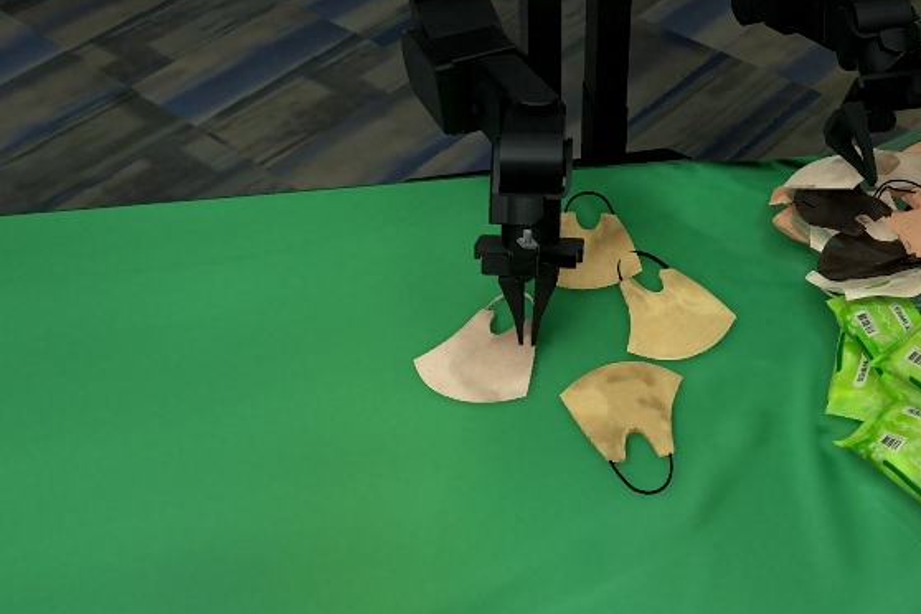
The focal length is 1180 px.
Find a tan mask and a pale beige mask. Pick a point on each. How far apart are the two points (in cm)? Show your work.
Tan mask: pixel (621, 400), depth: about 110.2 cm
Pale beige mask: pixel (492, 357), depth: about 114.2 cm
Gap across the image: about 12.7 cm
Depth gap = 114.2 - 110.2 = 4.0 cm
Straight-line distance = sqrt(gap across the image^2 + depth gap^2) = sqrt(12.7^2 + 4.0^2) = 13.3 cm
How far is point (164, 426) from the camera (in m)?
1.101
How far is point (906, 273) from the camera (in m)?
1.171
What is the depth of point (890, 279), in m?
1.170
